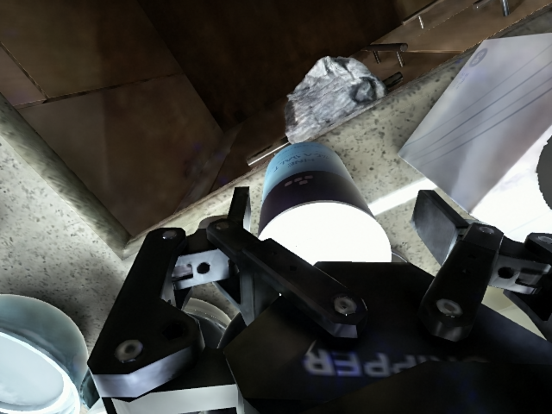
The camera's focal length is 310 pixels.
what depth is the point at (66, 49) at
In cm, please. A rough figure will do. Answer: 47 centimetres
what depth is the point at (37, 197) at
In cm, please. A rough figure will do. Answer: 32 centimetres
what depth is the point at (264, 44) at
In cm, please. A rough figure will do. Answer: 102 centimetres
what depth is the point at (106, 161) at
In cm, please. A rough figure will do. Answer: 43 centimetres
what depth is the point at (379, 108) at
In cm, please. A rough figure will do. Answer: 28 centimetres
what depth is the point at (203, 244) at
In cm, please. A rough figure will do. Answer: 11 centimetres
